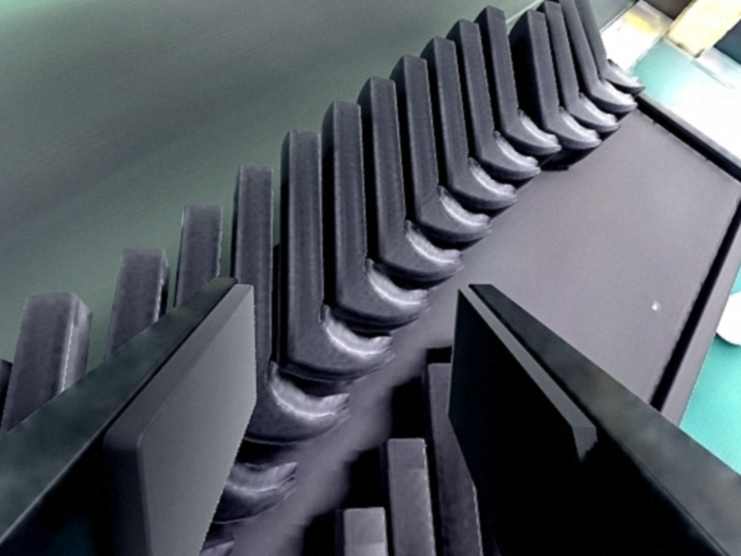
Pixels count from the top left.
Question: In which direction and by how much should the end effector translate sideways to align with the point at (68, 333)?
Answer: left 79mm

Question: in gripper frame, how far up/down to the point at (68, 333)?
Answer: down 15mm

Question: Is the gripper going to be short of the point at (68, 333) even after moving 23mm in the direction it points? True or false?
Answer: true

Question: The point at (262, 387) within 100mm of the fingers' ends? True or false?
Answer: true

